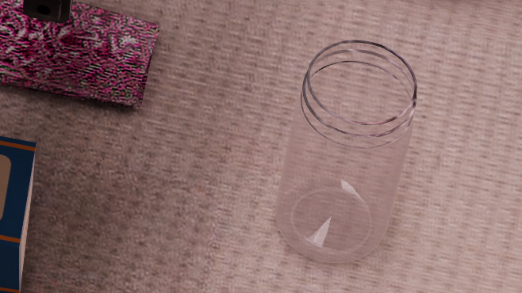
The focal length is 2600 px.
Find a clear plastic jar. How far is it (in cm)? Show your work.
Pixel: (353, 196)
Edges: (324, 262), (369, 41)
Apparent size = sqrt((369 - 324)^2 + (262 - 41)^2) = 226 px
Physical size ≈ 11.4 cm
Distance = focal length * physical size / apparent size = 2600 * 11.4 / 226 = 131.2 cm
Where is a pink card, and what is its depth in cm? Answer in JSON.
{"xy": [40, 86], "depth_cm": 130.7}
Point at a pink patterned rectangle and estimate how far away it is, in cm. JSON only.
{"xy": [46, 55], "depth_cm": 131.7}
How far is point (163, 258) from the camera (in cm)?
125.7
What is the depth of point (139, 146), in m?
1.297
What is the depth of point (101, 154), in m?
1.291
